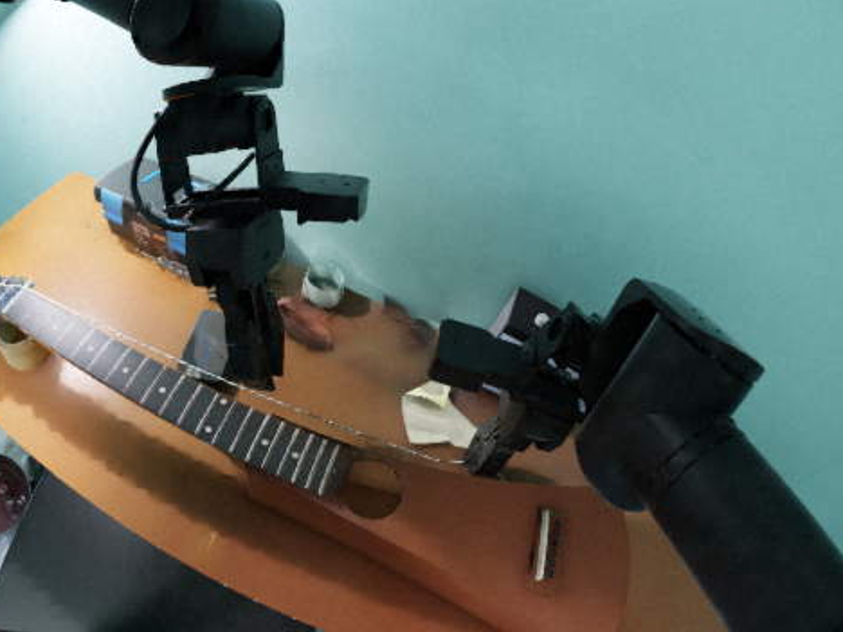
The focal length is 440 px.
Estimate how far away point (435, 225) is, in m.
0.53
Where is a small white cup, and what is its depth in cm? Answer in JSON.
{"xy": [330, 287], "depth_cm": 62.4}
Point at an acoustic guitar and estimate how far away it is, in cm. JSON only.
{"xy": [564, 586], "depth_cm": 39.5}
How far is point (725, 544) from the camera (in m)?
0.17
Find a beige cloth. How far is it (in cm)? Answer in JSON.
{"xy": [431, 415], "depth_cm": 56.2}
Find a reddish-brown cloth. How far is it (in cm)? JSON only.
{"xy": [301, 319], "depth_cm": 56.9}
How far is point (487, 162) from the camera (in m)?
0.45
